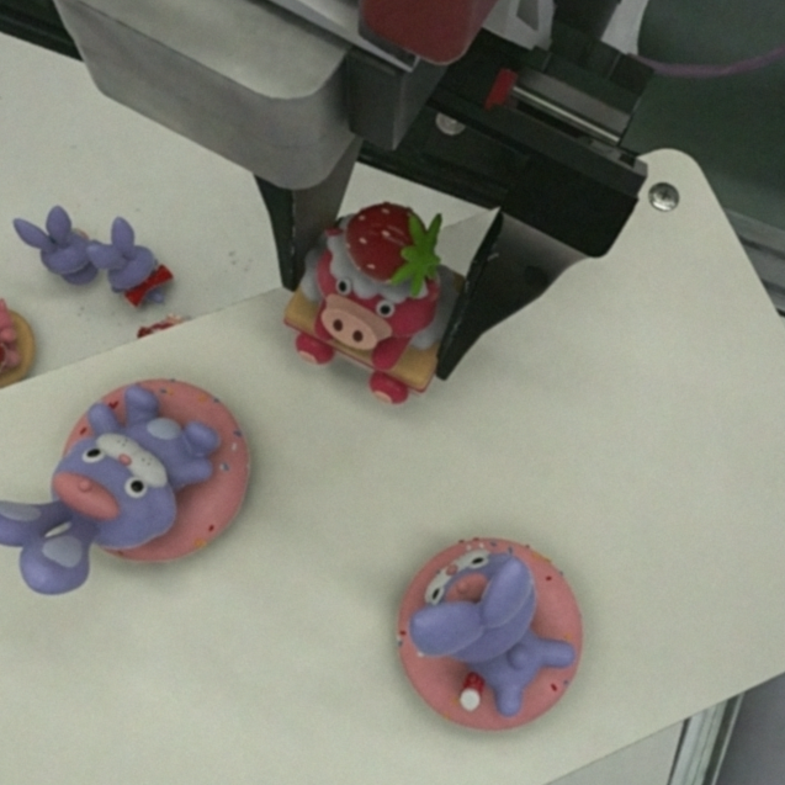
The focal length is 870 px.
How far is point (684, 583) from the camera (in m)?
0.314
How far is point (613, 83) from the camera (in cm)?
16.0
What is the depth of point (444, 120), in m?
0.732
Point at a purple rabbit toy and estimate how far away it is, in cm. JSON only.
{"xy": [131, 473], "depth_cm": 26.5}
